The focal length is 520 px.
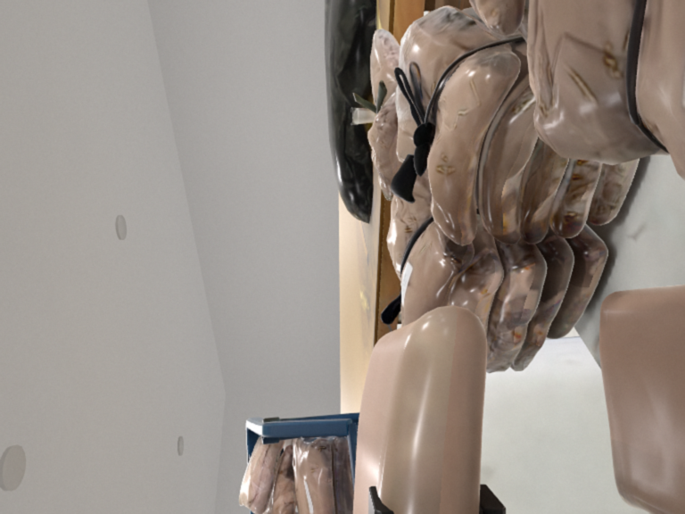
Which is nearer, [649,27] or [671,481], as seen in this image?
[649,27]

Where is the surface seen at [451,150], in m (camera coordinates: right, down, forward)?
(0.076, -0.074, 0.364)

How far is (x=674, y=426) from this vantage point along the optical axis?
27.2 cm

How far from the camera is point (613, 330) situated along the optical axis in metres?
0.332

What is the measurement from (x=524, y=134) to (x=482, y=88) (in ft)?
0.140

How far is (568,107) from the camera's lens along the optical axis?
0.194m

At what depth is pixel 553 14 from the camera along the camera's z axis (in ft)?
0.631

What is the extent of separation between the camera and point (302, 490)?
2.560 feet

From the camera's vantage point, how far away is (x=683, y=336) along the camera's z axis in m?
0.268

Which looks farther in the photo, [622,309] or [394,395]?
[622,309]

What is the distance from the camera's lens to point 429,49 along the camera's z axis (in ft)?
1.344

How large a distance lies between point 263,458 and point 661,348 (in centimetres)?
71.6

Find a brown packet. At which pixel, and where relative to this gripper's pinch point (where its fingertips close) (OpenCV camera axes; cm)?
[256, 473], offset (-17.2, 26.7, 67.9)

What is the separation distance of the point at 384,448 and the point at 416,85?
321 millimetres

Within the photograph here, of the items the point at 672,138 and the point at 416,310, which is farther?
the point at 416,310

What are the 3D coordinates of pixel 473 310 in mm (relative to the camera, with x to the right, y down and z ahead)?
(102, 42, 410)

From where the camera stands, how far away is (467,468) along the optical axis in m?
0.162

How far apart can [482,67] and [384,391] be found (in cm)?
22.5
